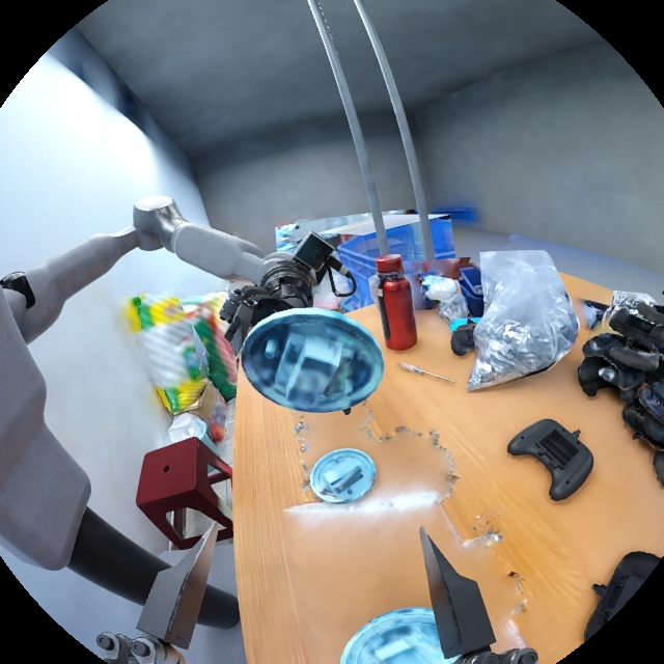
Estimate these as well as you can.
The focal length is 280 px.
From the viewpoint of this photo, the spot at (390, 241) is 101 centimetres away.
From the viewpoint of this photo, the black controller back shell at (555, 443) is 26 centimetres away.
From the viewpoint of this photo, the spot at (46, 447) is 21 centimetres away.
From the viewpoint of this photo, the spot at (354, 449) is 37 centimetres away.
From the viewpoint of this photo, the spot at (500, 353) is 38 centimetres away.
From the viewpoint of this photo, the spot at (344, 307) is 150 centimetres away.
The spot at (99, 244) and the black controller back shell at (555, 443) are 80 centimetres apart.
The range from the camera to the spot at (469, 280) is 60 centimetres.
